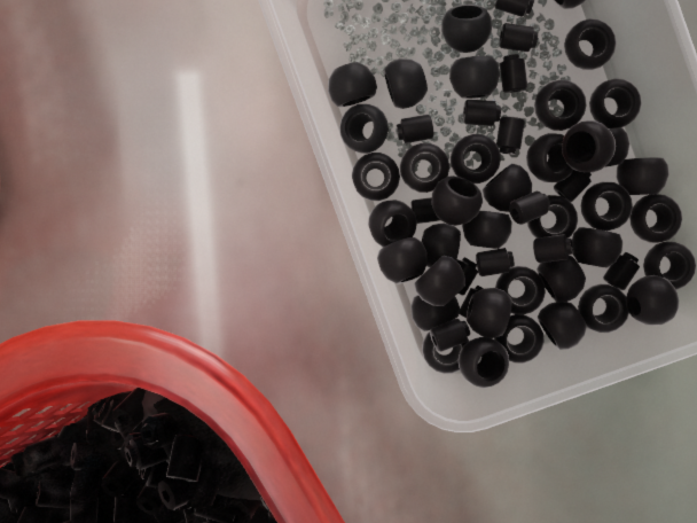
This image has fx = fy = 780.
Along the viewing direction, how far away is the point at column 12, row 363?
about 8.0 inches
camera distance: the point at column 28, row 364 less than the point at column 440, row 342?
yes
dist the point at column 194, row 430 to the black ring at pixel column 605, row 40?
about 7.7 inches
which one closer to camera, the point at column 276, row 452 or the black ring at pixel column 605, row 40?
the point at column 276, row 452
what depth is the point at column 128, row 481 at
about 9.9 inches
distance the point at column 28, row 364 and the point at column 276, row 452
about 2.7 inches
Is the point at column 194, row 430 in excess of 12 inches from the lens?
no
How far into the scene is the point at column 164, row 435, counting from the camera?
about 8.1 inches
